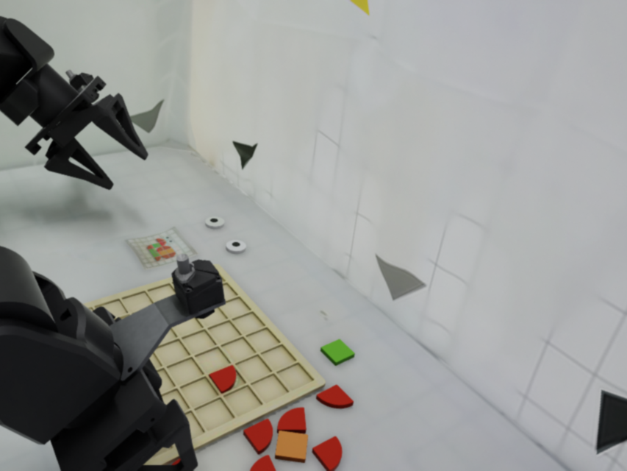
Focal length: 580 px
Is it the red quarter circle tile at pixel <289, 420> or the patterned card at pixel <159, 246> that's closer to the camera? the red quarter circle tile
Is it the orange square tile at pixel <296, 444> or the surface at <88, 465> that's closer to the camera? the surface at <88, 465>
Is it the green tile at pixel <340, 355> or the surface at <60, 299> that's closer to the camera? the surface at <60, 299>
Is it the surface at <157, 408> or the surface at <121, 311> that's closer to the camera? the surface at <157, 408>
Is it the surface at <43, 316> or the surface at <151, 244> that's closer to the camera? the surface at <43, 316>
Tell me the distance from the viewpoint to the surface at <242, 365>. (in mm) 549 millimeters
